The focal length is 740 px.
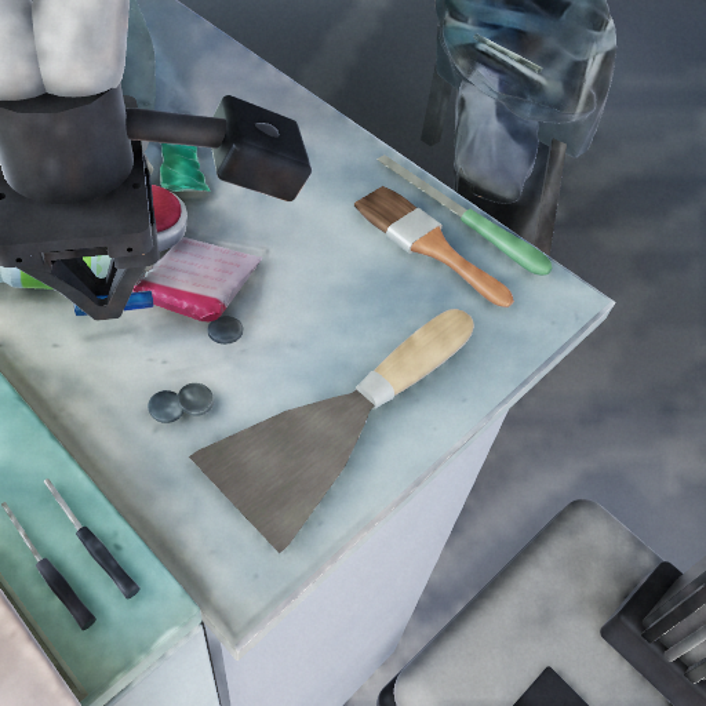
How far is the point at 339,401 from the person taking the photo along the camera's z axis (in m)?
0.442

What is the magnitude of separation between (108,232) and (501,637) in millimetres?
947

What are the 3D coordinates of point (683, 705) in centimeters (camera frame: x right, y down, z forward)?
(45.3, 48.3, 101.8)

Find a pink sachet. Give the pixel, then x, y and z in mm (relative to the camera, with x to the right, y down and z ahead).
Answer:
(215,281), at (-90, -47, 490)

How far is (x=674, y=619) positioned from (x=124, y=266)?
2.852ft

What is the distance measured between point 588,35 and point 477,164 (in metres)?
0.287

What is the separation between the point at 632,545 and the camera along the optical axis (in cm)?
118.4

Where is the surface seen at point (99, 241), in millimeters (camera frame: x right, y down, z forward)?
(-107, -47, 314)

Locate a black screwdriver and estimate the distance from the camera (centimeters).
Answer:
(83, 621), 33.6 centimeters

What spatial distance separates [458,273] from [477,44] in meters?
0.784

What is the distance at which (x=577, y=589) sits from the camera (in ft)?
3.709

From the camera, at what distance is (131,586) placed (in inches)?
13.72

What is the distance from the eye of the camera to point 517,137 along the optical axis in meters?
1.291

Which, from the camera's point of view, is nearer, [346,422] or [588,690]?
[346,422]

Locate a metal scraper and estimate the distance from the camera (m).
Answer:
(275, 494), 0.403 m

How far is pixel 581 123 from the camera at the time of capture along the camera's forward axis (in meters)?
1.279

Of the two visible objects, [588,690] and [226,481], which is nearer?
[226,481]

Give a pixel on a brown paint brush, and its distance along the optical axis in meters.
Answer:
[379,214], 0.541 meters

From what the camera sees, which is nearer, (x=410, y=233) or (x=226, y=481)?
(x=226, y=481)

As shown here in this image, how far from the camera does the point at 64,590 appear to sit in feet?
1.127

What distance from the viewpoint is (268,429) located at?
42.7 cm
